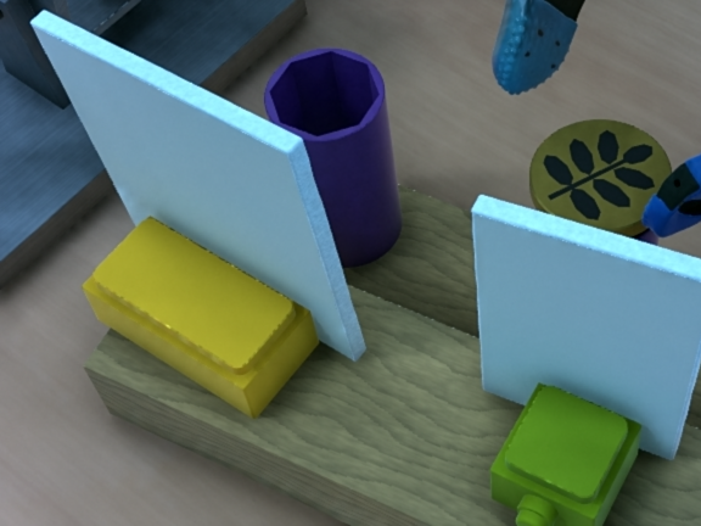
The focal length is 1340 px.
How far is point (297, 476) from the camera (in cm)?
39.5
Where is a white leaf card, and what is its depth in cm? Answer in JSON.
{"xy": [575, 322], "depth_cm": 33.9}
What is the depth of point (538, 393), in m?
0.37
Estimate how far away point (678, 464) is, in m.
0.38
